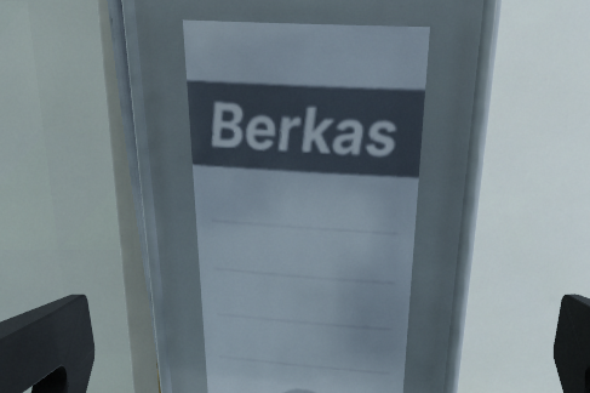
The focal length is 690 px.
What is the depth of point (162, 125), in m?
0.143
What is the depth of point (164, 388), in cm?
17.1
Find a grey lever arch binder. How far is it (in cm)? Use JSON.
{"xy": [350, 73], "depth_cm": 13.2}
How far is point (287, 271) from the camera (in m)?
0.152
